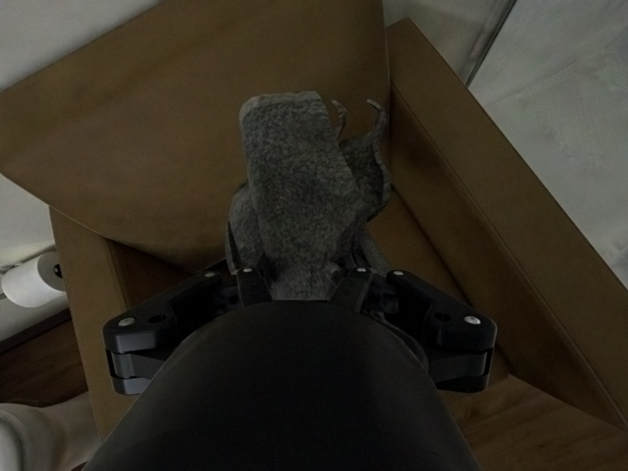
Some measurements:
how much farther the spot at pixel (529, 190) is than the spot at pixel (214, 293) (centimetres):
25.4
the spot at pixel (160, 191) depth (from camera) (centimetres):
43.3
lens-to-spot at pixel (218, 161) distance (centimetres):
43.0
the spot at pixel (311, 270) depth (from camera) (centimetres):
16.6
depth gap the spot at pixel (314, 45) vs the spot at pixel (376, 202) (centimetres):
14.8
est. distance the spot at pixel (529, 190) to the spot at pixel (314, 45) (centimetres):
36.5
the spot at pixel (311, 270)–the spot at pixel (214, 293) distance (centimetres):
5.7
